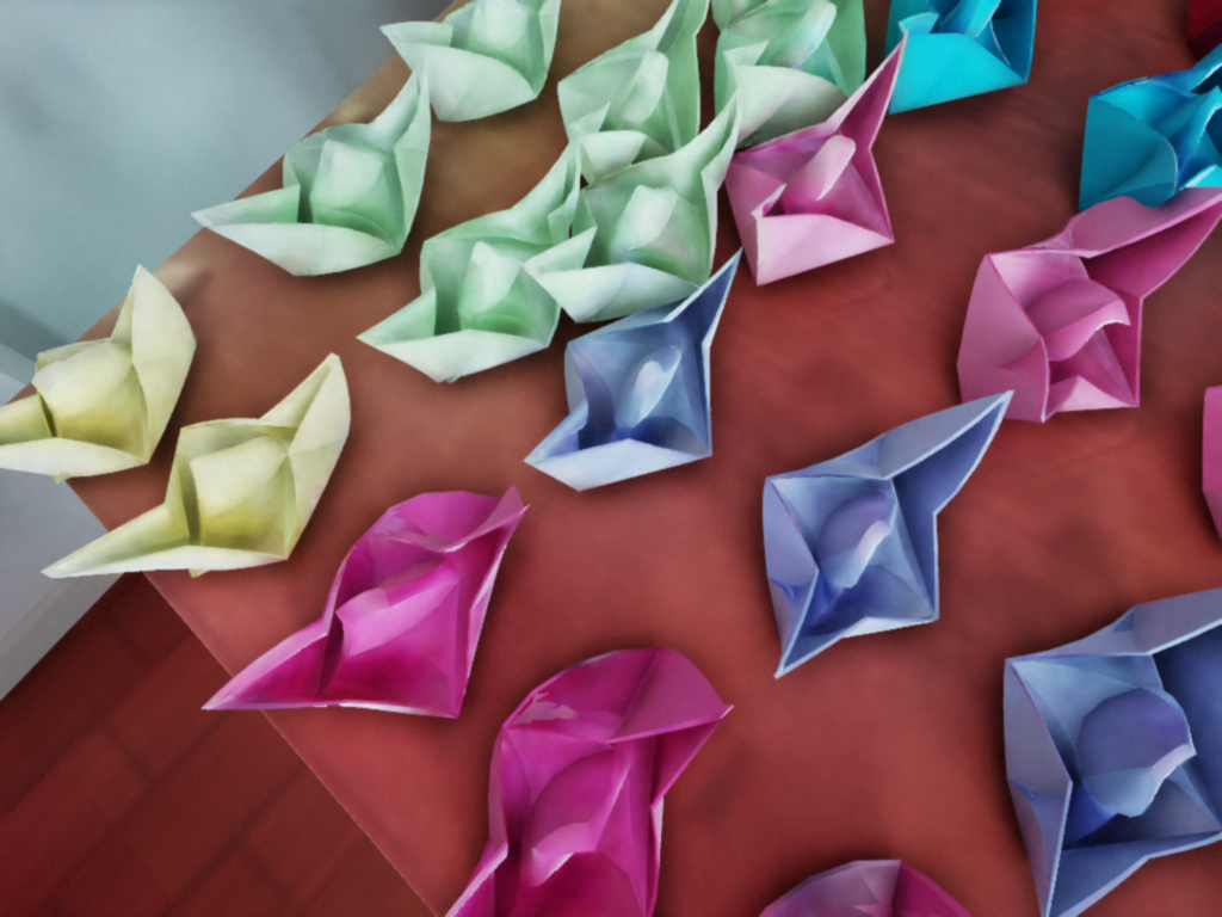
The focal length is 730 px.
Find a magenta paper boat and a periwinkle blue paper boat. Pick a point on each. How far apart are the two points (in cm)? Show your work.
Magenta paper boat: at (602, 742), depth: about 14.6 cm
Periwinkle blue paper boat: at (826, 547), depth: about 15.9 cm
Offset in the image plane: about 6.1 cm
Depth offset = 15.9 - 14.6 = 1.3 cm
Straight-line distance = sqrt(offset in the image plane^2 + depth offset^2) = sqrt(6.1^2 + 1.3^2) = 6.2 cm
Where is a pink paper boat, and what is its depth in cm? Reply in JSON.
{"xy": [1073, 345], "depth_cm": 16.4}
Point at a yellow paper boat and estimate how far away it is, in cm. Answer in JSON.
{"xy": [239, 481], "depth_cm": 18.0}
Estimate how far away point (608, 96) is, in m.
0.218
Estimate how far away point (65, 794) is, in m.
0.922
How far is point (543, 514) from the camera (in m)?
0.188
